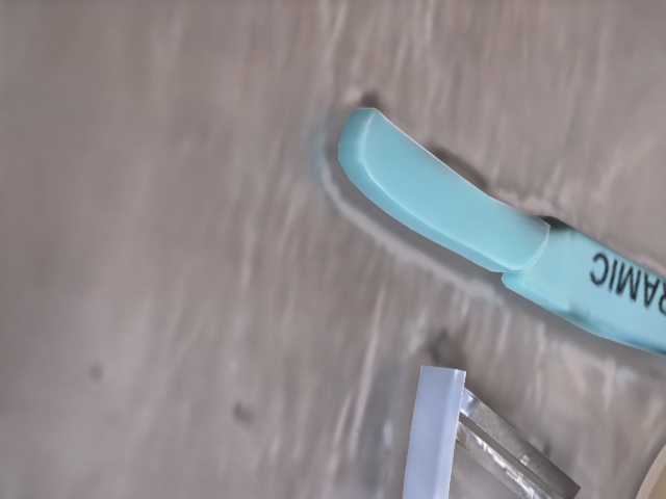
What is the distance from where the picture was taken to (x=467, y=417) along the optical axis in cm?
57.9

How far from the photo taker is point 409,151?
1.842 feet

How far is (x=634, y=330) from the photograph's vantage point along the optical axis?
2.060ft

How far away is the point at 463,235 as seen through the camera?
1.891 ft

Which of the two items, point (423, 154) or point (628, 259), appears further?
point (628, 259)

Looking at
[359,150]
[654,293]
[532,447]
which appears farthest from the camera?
[654,293]

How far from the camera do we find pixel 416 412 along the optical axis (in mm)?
574

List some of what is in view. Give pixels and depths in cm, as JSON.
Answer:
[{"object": "light blue peeler", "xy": [432, 416], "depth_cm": 57.0}, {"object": "teal fruit knife", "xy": [445, 192], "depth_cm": 57.1}]

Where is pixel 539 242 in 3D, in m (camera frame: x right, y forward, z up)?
(0.049, 0.596, 0.002)

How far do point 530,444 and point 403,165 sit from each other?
3.11 inches

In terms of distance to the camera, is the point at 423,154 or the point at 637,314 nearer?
the point at 423,154

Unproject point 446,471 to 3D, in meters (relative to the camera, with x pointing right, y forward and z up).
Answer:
(0.026, 0.568, -0.050)

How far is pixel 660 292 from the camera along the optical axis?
63.5 centimetres

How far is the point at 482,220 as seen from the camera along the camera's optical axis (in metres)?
0.58

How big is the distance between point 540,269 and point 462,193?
0.118 feet

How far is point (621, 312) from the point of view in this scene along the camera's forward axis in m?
0.62

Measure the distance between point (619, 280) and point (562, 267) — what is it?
0.02m

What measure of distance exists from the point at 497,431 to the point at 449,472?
23 mm
